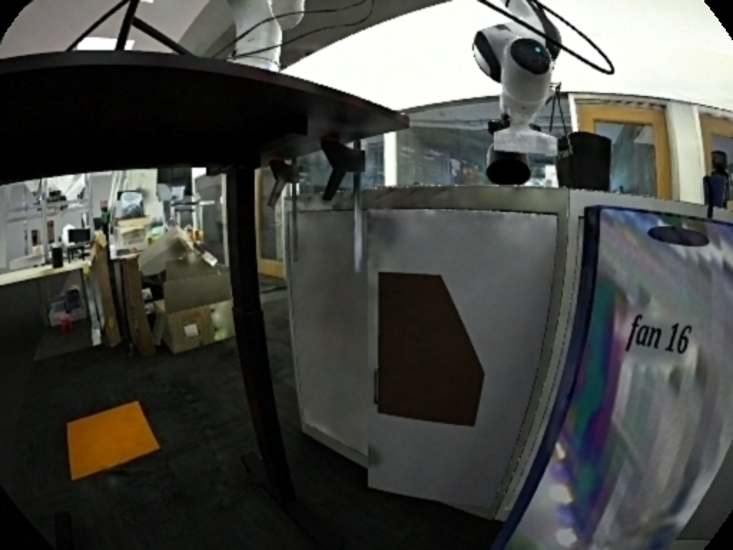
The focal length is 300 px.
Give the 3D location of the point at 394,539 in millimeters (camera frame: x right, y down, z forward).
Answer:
(90, 853, 700)

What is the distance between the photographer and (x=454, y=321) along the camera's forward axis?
669mm

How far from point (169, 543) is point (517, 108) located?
4.971 ft

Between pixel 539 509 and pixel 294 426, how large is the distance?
115.0 centimetres

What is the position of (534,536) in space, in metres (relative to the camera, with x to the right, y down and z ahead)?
(0.392, 0.608, 0.428)

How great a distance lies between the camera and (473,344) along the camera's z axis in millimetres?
663

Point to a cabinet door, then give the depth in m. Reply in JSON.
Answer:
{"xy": [461, 364], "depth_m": 0.681}

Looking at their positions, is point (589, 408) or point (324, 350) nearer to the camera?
point (589, 408)

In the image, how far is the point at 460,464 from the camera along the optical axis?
734mm

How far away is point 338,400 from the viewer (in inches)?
41.91

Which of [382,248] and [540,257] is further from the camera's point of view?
[382,248]

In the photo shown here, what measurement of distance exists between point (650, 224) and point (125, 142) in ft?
3.168

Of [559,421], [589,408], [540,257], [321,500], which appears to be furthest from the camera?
[321,500]

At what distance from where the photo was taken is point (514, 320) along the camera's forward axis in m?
0.620

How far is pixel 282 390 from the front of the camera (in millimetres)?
1614

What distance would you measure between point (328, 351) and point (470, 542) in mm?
849

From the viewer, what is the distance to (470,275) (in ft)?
2.094

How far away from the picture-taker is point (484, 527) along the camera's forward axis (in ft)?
2.298
